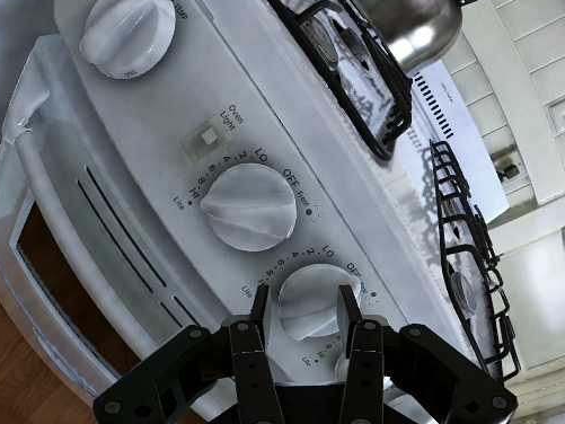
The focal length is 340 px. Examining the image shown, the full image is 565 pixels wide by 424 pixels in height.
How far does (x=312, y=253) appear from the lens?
0.680 ft

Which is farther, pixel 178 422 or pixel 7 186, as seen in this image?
pixel 178 422

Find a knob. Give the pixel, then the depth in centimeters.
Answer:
[244,202], 17.7 centimeters

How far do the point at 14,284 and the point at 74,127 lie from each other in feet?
1.475

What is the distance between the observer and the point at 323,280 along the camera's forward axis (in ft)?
0.646

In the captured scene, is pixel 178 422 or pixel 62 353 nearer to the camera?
pixel 178 422

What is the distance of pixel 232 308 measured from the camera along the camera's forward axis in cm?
21.9

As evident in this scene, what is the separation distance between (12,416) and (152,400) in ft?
2.933

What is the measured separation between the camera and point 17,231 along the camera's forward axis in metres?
0.367

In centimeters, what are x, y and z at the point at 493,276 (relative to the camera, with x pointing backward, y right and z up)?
(-96.4, 69.6, -21.8)

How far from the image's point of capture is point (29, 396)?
606 mm

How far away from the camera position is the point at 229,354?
0.127 metres

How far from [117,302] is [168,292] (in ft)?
0.147

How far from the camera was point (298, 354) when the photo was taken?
8.99 inches

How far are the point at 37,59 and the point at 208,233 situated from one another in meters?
0.214

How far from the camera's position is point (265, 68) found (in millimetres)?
179

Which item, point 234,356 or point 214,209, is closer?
point 234,356

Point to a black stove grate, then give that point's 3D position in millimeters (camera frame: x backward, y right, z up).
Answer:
(402, 99), at (-241, 92, 86)

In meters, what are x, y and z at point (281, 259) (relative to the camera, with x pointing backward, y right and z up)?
(-0.209, -0.001, -0.030)
